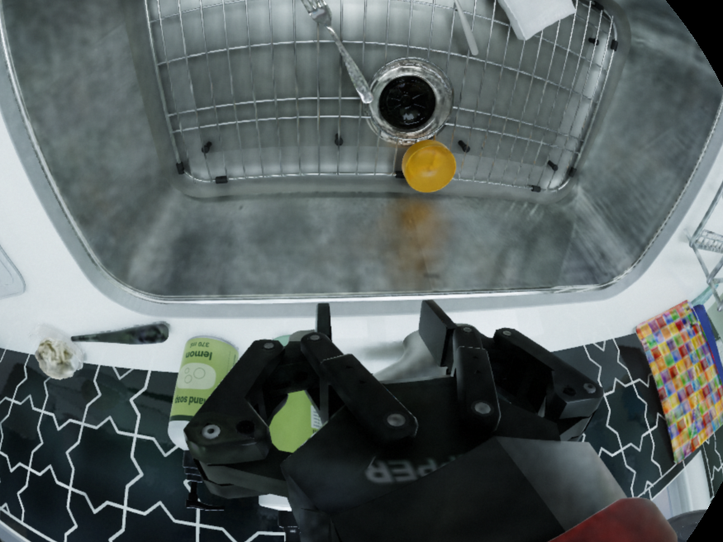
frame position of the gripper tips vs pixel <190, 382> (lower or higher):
Higher
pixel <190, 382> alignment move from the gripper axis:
Left by 16 cm; down by 11 cm
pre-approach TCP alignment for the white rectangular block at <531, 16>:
Right by 23 cm; up by 31 cm
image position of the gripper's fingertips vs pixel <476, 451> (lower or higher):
Higher
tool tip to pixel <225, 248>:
24 cm
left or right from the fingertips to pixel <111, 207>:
Left
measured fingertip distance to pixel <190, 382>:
22 cm
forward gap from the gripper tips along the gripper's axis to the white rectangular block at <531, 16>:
14 cm
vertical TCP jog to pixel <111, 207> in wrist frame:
Up by 6 cm
